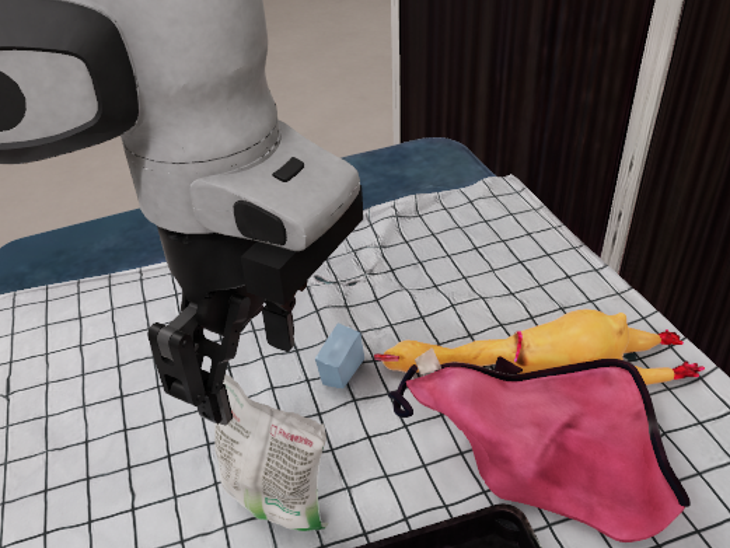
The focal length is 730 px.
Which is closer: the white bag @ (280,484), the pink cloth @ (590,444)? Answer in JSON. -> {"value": "white bag"}
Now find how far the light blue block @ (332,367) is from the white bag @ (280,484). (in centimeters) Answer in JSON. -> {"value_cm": 16.8}
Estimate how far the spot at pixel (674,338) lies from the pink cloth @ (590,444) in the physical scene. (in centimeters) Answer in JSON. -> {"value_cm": 19.2}
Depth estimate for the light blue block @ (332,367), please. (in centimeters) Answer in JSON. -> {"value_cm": 72.9}
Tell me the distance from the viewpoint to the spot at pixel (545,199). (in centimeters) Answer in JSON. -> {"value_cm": 148.3}
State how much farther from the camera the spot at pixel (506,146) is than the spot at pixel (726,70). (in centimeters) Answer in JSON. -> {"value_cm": 45.2}
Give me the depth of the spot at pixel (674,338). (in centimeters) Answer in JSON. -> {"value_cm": 79.3}
